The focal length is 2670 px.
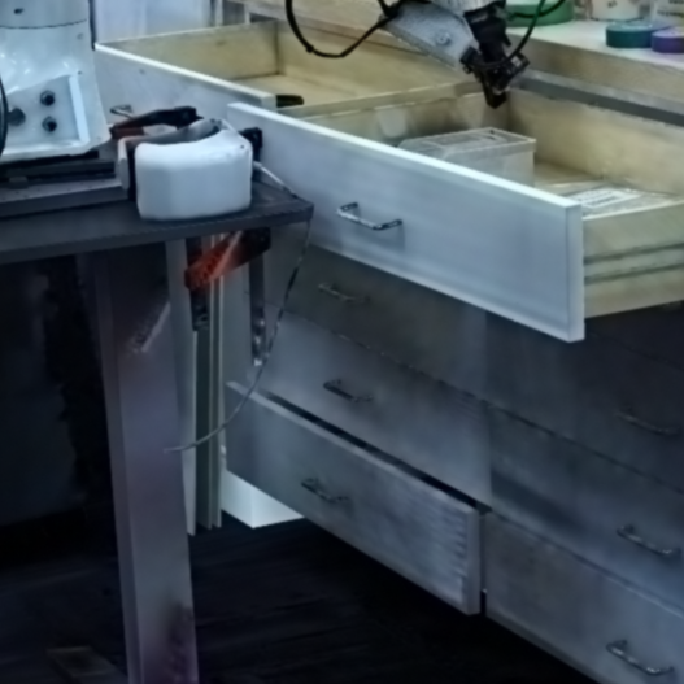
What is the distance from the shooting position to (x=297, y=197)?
9.691ft

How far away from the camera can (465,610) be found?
11.403 ft

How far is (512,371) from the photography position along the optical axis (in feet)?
10.972

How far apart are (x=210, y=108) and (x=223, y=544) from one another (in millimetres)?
996

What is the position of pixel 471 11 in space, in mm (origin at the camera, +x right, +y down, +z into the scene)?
(148, -379, 3078)

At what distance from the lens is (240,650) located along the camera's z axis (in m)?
3.689

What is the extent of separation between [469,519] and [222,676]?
424 mm

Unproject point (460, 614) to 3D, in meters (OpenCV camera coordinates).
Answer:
(0.167, 0.385, 3.786)

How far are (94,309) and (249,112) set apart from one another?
95.0 centimetres

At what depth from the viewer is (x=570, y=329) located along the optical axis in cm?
252.3

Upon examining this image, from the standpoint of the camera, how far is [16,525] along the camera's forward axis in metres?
4.281

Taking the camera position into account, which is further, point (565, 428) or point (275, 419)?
point (275, 419)

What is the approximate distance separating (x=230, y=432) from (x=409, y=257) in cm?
134.6

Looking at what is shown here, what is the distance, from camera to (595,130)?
122.86 inches

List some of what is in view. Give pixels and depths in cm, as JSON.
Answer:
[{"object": "headset", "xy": [190, 181], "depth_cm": 285.5}]

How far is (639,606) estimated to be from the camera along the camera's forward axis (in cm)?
313.7
